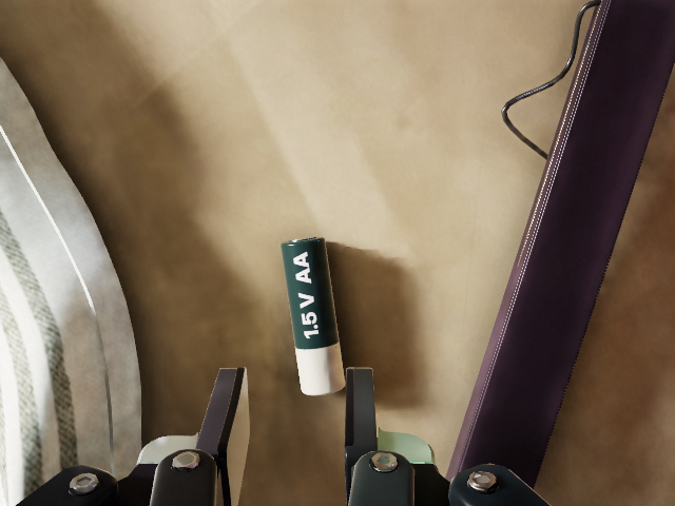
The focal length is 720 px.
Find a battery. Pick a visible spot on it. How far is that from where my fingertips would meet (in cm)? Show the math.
Where the fingertips would meet: at (297, 402), depth ≈ 18.8 cm
Battery: at (322, 377), depth ≈ 22.3 cm
Forward = object depth - fingertip depth = 22.3 - 18.8 = 3.5 cm
Right of the fingertips ≈ 0.6 cm
Down from the fingertips ≈ 0.0 cm
Total distance = √(forward² + right² + down²) = √(3.5² + 0.6² + 0.0²) = 3.6 cm
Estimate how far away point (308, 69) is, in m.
0.229
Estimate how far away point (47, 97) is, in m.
0.220
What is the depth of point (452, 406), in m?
0.244
